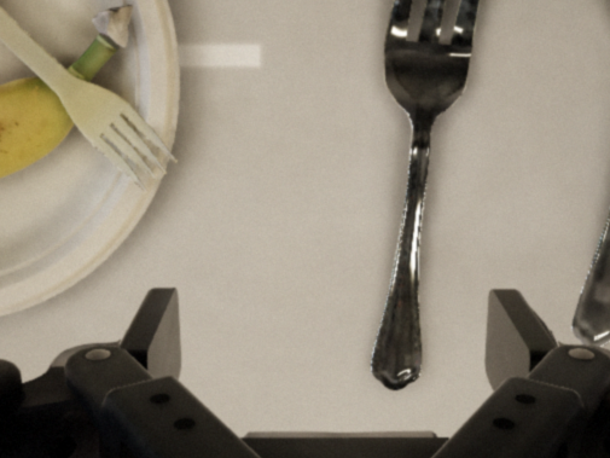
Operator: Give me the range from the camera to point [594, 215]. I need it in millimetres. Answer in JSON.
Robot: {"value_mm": 411}
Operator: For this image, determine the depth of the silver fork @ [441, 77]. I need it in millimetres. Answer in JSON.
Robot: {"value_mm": 399}
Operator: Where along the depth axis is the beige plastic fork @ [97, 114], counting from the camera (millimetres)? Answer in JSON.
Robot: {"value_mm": 391}
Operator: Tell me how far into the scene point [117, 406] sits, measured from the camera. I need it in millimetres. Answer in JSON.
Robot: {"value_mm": 129}
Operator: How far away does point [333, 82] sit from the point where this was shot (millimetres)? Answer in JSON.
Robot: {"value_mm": 406}
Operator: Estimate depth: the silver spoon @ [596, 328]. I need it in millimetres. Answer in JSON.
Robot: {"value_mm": 419}
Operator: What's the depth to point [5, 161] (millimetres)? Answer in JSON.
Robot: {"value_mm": 390}
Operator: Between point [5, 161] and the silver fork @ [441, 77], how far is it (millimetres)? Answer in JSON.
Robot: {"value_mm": 202}
